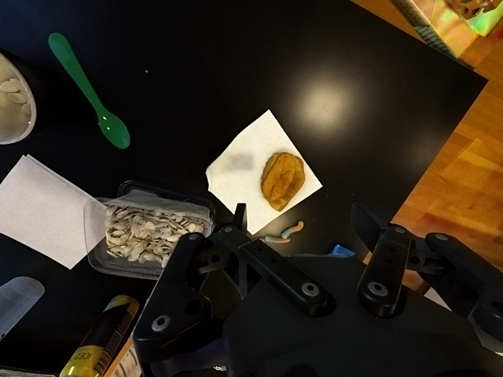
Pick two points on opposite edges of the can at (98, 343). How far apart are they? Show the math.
True size ≈ 5.7 cm
Endpoints: (86, 335), (113, 354)
Size in the image = √((113 - 86)² + (354 - 335)²) = 33 px
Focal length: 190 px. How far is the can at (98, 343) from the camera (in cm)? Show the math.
Distance = focal length · true size / size in the image = 190 · 5.7 / 33 = 32.8 cm
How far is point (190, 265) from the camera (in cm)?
8.6
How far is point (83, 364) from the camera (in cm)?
29.9
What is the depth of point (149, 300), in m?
0.069
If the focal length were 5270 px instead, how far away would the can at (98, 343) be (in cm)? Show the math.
Distance = focal length · true size / size in the image = 5270 · 5.7 / 33 = 910.3 cm
